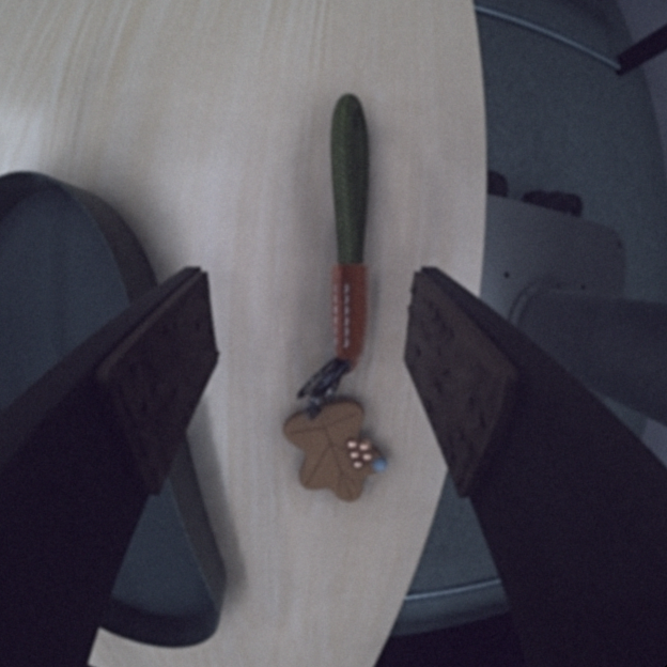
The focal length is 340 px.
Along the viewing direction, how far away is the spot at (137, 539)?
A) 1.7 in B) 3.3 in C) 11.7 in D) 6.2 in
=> D) 6.2 in
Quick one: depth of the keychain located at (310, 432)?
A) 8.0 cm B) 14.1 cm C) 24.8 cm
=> B) 14.1 cm
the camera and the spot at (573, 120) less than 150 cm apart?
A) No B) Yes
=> B) Yes
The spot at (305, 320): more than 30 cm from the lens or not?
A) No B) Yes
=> A) No
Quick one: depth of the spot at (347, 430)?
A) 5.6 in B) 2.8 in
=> A) 5.6 in
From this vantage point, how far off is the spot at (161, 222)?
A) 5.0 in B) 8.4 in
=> A) 5.0 in
